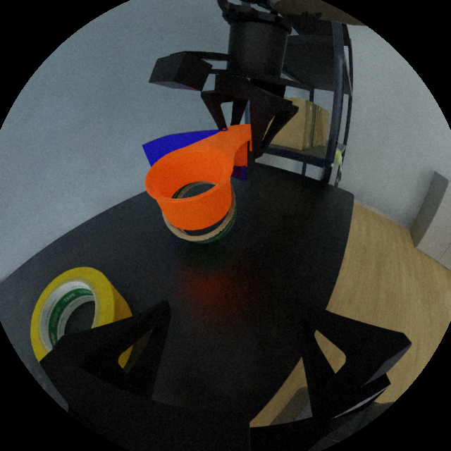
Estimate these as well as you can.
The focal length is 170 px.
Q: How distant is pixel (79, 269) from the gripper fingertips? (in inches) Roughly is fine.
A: 6
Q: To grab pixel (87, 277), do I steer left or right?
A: left
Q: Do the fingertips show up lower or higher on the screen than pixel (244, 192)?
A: lower
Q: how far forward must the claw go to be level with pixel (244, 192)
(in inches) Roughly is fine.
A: 10
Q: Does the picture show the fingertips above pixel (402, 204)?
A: no
